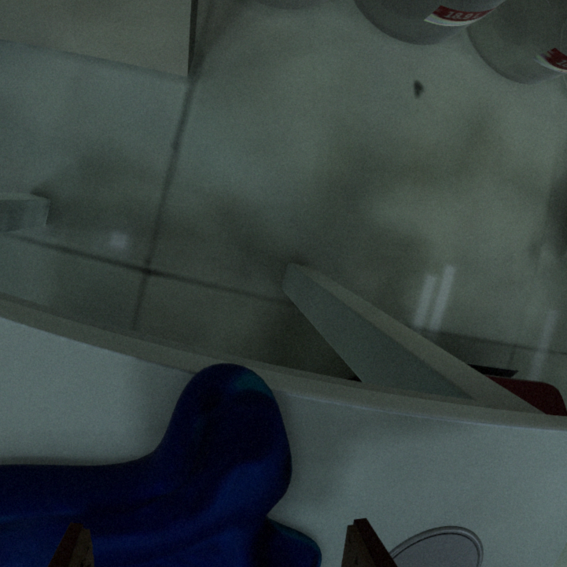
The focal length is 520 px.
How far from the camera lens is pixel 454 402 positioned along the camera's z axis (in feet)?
0.91

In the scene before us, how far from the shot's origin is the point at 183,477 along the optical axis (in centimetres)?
18.4

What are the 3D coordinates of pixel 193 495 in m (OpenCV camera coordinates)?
(-0.032, 0.084, 0.191)

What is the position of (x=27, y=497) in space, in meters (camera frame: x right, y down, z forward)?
(-0.098, 0.090, 0.180)

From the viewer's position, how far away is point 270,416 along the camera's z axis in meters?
0.20

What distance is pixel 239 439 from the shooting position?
7.73 inches

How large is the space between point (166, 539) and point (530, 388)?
0.82 meters

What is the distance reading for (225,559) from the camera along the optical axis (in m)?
0.20

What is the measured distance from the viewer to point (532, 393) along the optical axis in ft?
2.80

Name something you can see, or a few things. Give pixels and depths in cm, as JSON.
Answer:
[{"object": "blue cloth", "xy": [232, 456], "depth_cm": 19.8}]

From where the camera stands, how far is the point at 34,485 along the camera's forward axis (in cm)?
18.5

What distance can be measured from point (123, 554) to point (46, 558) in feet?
0.11

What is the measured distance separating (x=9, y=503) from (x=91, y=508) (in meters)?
0.03

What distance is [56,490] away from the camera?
0.18 meters
